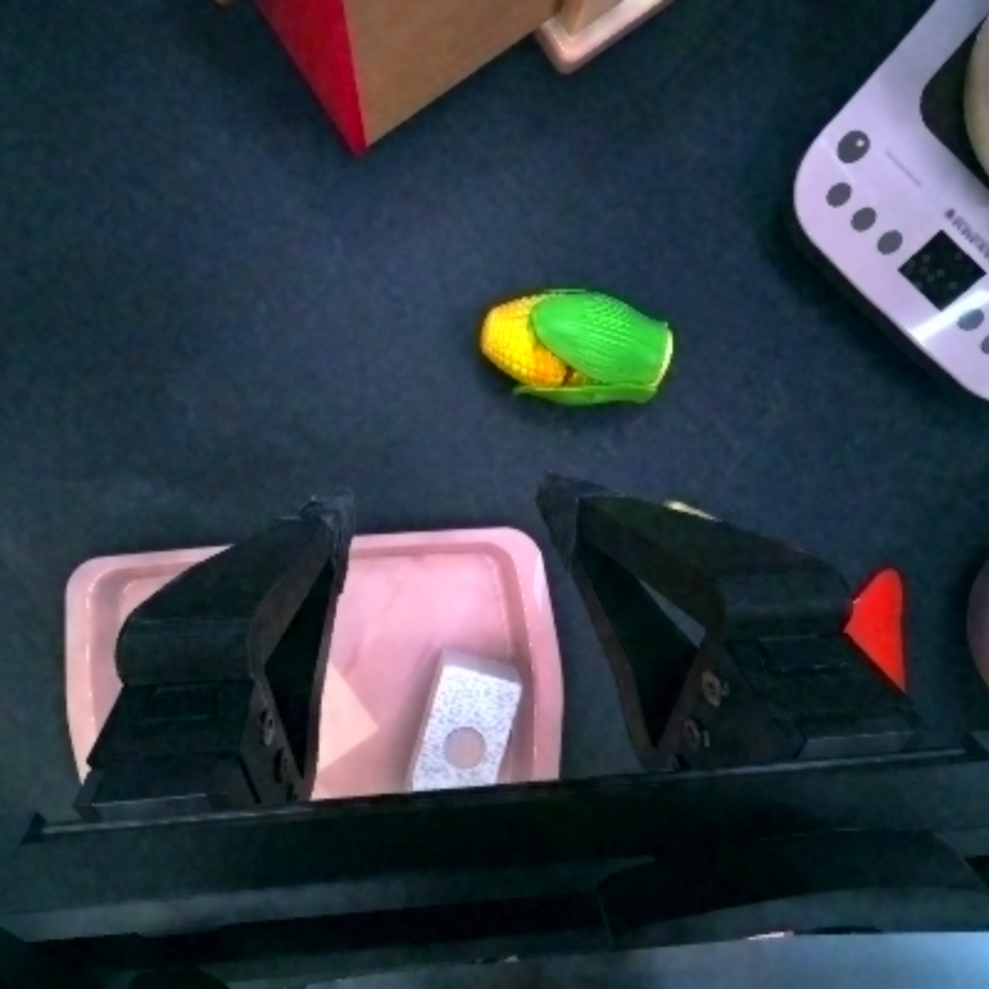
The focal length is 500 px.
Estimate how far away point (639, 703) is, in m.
0.105
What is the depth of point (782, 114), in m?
0.235
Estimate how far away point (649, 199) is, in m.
0.236
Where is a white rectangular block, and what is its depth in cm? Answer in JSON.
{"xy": [463, 688], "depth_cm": 22.1}
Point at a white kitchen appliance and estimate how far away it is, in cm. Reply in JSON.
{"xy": [874, 223], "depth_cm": 20.9}
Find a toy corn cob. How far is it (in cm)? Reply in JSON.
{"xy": [634, 347], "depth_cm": 19.7}
